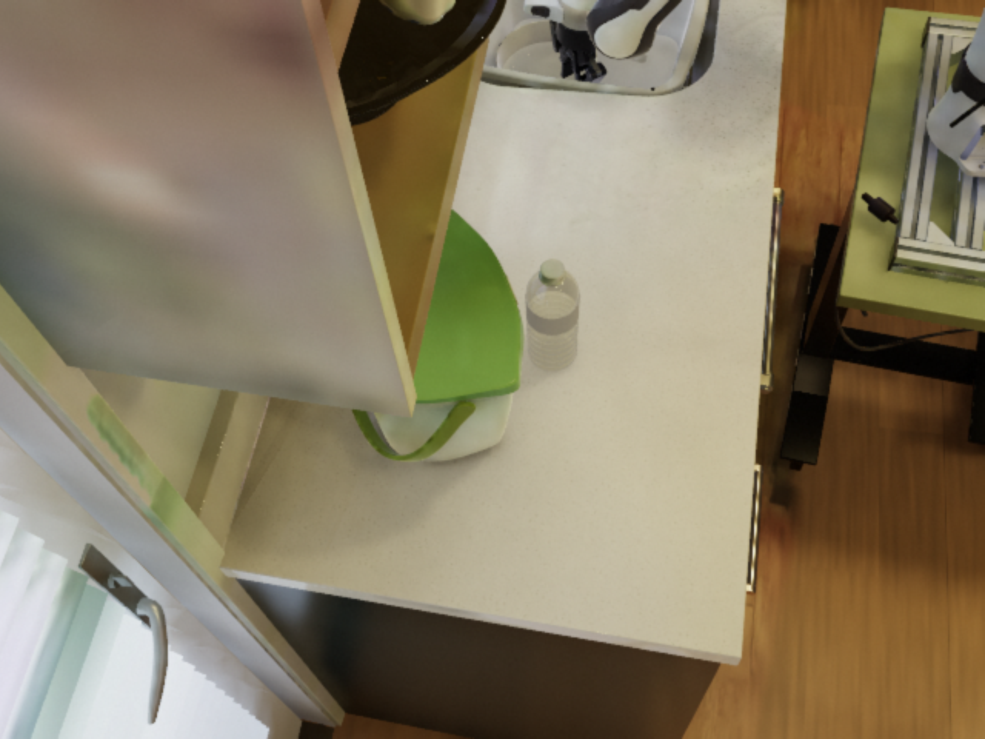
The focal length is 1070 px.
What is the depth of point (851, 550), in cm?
214.9
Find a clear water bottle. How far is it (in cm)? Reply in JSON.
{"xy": [542, 310], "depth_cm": 127.3}
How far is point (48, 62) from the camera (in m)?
0.559
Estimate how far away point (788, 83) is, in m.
2.745
